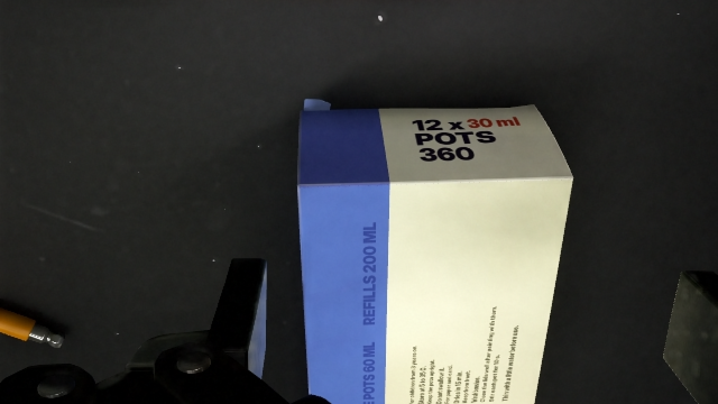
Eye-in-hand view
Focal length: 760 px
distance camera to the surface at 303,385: 29 centimetres
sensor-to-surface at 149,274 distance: 26 centimetres
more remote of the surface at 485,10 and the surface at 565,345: the surface at 565,345
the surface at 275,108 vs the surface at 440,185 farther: the surface at 275,108
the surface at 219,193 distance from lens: 24 centimetres
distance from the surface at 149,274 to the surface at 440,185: 12 centimetres
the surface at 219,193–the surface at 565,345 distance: 14 centimetres
